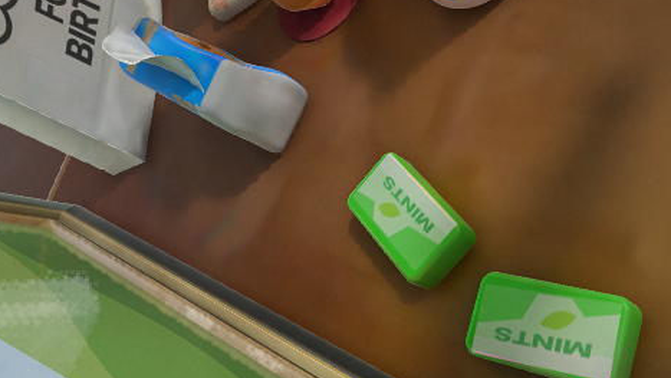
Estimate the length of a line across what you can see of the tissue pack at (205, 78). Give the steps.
True size ≈ 15.1 cm
Endpoints: (110, 33), (297, 122)
Size in pixels = √((297 − 110)² + (122 − 33)²) = 207 px
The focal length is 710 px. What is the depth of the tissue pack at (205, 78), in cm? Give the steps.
Distance = focal length × true size / size in pixels = 710 × 15.1 / 207 = 51.8 cm
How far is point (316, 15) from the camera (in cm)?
55.9
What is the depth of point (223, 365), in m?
0.399
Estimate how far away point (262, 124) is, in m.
0.509
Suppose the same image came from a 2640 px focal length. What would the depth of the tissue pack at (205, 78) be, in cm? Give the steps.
Distance = focal length × true size / size in pixels = 2640 × 15.1 / 207 = 192.6 cm
